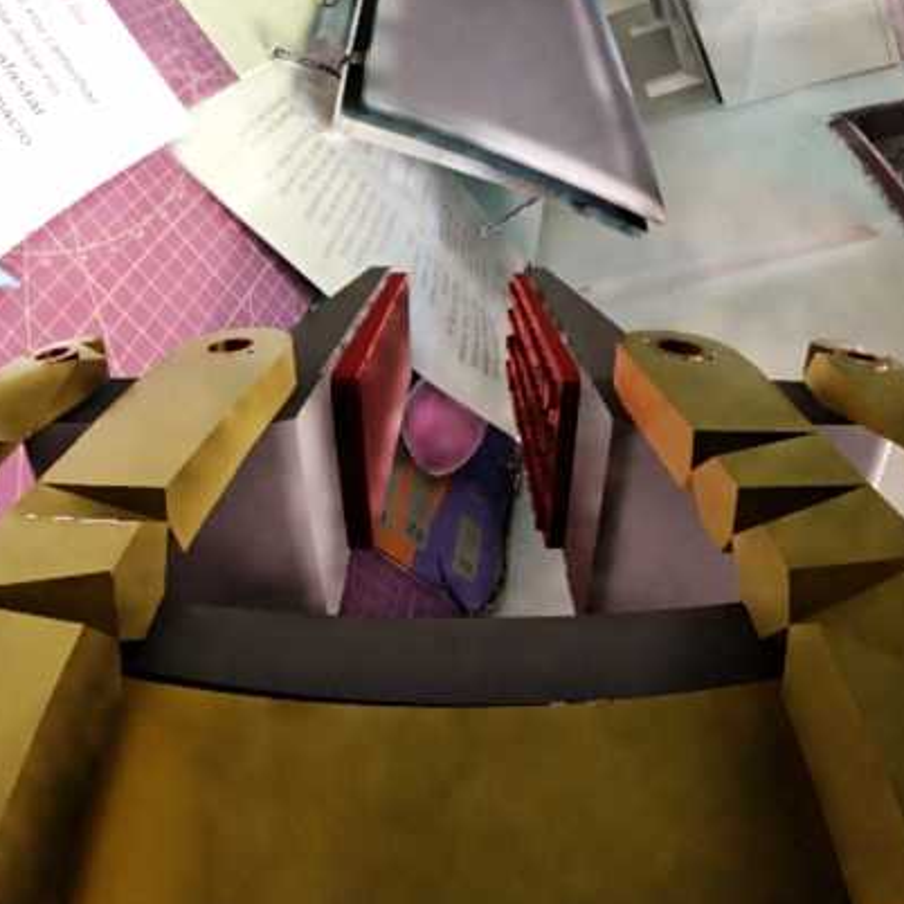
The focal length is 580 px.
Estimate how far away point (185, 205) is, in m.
0.226
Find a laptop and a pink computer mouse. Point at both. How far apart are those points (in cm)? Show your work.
Laptop: at (486, 106), depth ≈ 33.7 cm
Pink computer mouse: at (432, 430), depth ≈ 32.4 cm
Offset in the image plane ≈ 21.1 cm
Depth offset = 33.7 - 32.4 = 1.3 cm
Distance = √(offset in the image plane² + depth offset²) = √(21.1² + 1.3²) = 21.1 cm
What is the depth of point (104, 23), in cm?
17.9
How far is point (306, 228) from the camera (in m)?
0.279
